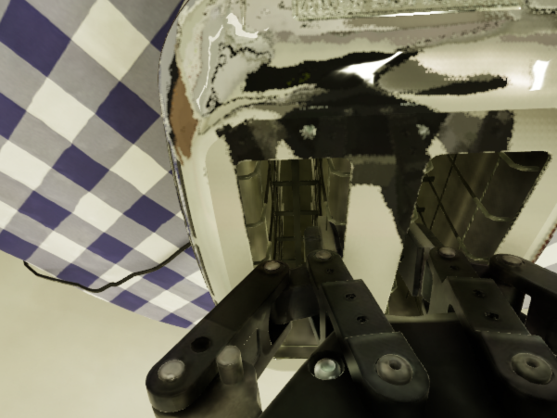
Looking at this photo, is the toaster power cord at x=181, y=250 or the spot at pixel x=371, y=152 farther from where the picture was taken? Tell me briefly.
My answer is the toaster power cord at x=181, y=250.

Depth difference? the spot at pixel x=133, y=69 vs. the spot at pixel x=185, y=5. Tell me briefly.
Roughly 17.9 cm farther from the camera.

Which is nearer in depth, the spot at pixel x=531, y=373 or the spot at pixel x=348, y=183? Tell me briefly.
the spot at pixel x=531, y=373

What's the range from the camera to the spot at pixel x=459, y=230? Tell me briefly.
I'd say 16.5 cm.

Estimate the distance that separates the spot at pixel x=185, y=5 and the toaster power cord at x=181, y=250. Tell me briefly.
Around 34.9 cm, point to point.

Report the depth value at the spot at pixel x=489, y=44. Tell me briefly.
8.4 cm from the camera.

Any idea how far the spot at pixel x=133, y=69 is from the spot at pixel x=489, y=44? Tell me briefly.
roughly 26.2 cm

